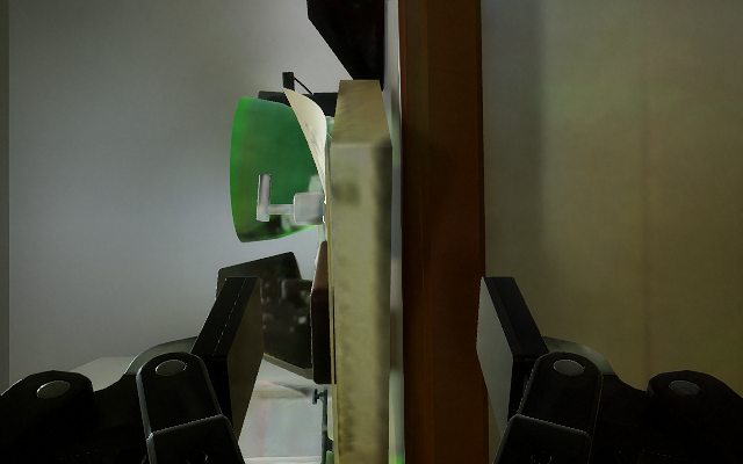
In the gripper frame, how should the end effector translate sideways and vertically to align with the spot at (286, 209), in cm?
left by 6.5 centimetres and down by 8.6 centimetres
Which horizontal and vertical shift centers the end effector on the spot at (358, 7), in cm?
left by 0.8 centimetres and up by 6.2 centimetres
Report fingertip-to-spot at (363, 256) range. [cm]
8.0 centimetres
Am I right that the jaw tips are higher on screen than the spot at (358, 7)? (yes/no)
no
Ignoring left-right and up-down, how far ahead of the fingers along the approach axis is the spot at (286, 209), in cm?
31.9 centimetres
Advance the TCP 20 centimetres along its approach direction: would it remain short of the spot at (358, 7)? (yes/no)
yes
